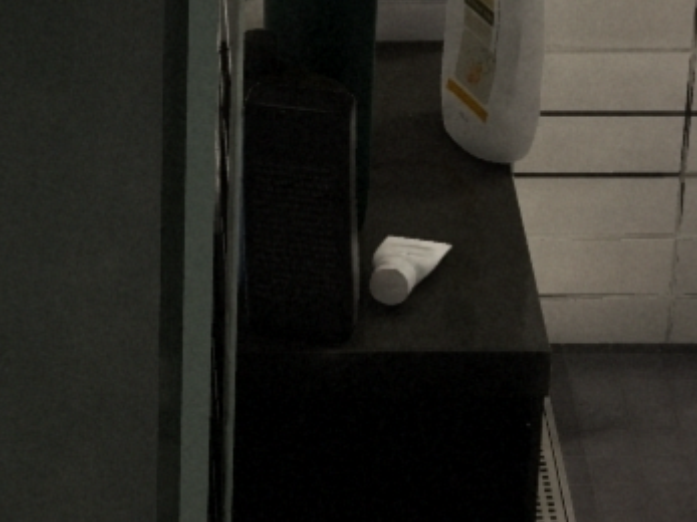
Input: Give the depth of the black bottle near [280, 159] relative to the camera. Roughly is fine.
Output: around 2.6 m
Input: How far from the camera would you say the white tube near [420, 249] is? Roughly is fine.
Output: around 2.7 m
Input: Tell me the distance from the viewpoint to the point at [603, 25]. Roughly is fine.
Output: around 4.3 m
